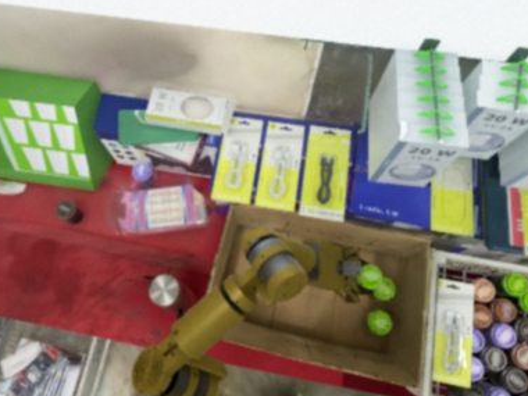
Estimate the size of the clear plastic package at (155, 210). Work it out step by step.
Actual span ≈ 23.6 cm
Edges: (115, 215), (205, 204)
Span in the image = sqrt((205 - 115)^2 + (215 - 204)^2) = 91 px
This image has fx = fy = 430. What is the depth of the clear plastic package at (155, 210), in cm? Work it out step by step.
Distance from the camera = focal length * actual span / span in the image = 430 * 23.6 / 91 = 111.5 cm
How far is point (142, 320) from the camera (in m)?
1.305
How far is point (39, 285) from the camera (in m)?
1.358
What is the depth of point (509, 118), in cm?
65.6
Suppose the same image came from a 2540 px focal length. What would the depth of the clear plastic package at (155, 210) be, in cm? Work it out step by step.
Distance from the camera = focal length * actual span / span in the image = 2540 * 23.6 / 91 = 658.7 cm
